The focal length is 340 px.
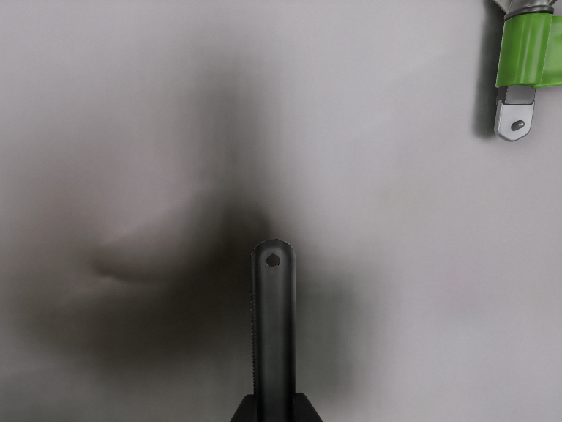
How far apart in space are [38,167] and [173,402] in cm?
10.5

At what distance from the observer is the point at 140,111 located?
11.4 cm

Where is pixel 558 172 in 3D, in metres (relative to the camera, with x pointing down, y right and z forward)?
(-0.014, 0.102, 0.124)

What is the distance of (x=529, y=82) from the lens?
0.099 m

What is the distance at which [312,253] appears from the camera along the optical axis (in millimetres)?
128

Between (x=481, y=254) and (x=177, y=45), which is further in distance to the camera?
(x=481, y=254)

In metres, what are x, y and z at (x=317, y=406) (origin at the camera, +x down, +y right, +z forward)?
(0.084, 0.015, 0.145)

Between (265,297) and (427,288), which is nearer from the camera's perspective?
(265,297)

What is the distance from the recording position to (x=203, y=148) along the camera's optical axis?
0.118 m

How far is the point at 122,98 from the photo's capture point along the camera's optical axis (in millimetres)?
113

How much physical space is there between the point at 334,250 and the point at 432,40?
3.10 inches

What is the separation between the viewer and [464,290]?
13.4 cm

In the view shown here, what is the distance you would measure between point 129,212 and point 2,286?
57 mm

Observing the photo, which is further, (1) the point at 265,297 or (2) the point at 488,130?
(2) the point at 488,130

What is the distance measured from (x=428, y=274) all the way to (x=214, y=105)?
0.333 ft

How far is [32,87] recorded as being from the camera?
0.365 feet

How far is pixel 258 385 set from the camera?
93mm

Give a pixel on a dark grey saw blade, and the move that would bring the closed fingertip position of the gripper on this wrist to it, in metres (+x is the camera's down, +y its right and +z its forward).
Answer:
(279,342), offset (-0.022, 0.001, -0.006)
